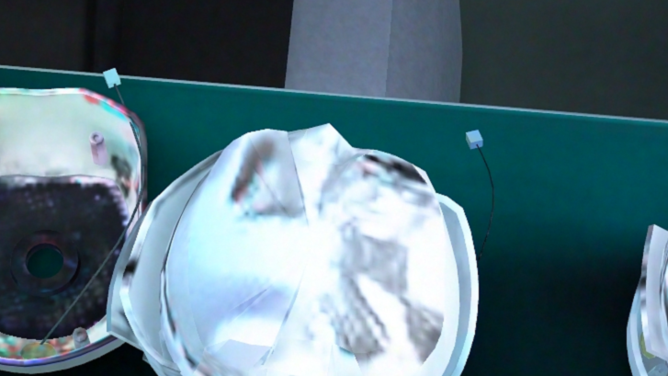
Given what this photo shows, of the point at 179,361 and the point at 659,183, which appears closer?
the point at 179,361

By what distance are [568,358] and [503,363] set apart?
0.065ft

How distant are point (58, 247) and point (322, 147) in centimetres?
12.4

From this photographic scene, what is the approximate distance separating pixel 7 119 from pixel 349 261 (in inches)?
5.84

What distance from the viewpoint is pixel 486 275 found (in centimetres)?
55.8

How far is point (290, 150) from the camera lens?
0.455m

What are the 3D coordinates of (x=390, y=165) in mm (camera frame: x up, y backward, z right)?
(6, -465, 14)

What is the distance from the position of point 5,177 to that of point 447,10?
0.594 m

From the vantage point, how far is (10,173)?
0.560 m

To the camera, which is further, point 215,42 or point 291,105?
point 215,42

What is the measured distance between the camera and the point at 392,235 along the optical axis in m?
0.455

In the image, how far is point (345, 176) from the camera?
1.502 ft

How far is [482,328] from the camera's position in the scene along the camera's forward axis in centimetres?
55.1

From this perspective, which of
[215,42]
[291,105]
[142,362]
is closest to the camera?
[142,362]

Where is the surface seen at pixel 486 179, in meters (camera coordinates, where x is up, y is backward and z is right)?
(0.003, -0.571, 0.048)

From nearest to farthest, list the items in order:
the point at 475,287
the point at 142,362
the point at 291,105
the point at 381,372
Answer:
the point at 381,372 → the point at 475,287 → the point at 142,362 → the point at 291,105

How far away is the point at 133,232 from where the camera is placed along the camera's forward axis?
489 millimetres

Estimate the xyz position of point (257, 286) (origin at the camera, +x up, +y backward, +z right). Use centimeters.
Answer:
(-2.4, -44.3, -1.9)

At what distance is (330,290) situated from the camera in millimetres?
444

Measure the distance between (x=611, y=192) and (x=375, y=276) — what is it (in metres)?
0.147

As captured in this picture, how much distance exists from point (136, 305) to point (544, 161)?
0.158m

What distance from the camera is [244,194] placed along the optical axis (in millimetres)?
454

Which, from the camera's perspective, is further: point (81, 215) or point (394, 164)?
point (81, 215)
